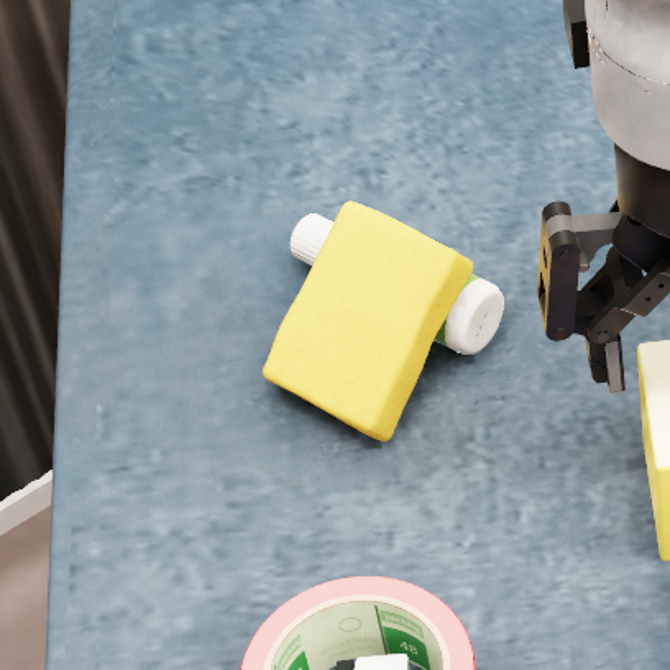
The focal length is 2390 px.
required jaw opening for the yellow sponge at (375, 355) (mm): 70
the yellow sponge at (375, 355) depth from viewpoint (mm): 1130
